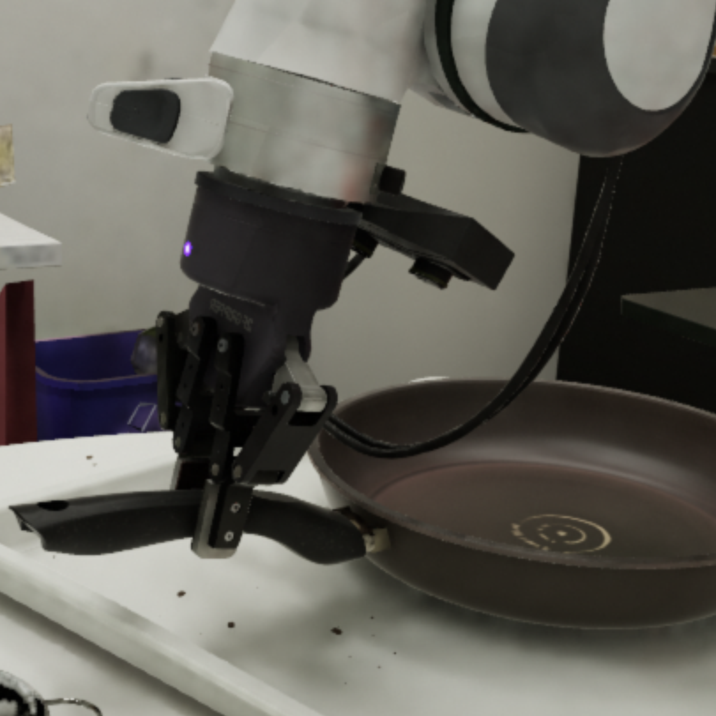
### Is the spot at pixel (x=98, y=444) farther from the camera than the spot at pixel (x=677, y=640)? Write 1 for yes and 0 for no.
1

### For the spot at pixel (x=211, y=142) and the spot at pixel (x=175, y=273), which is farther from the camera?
the spot at pixel (x=175, y=273)

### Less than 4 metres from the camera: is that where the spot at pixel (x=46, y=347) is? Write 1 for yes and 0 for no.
1

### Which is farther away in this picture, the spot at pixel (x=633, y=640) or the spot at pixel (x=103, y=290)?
the spot at pixel (x=103, y=290)

